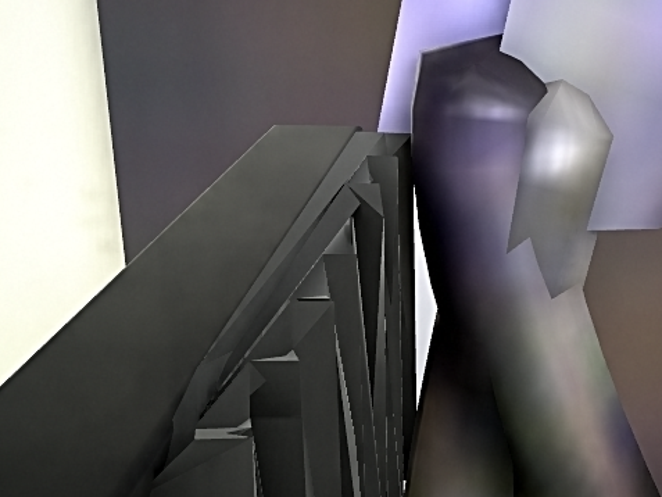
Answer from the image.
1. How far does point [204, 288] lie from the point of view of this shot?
5.4 centimeters
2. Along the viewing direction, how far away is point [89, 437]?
4.2 centimeters
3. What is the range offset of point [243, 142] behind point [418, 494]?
11.0 centimeters
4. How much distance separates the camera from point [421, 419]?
8.1 centimeters
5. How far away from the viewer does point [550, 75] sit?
7.4 centimeters
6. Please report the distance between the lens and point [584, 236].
7.5 centimeters
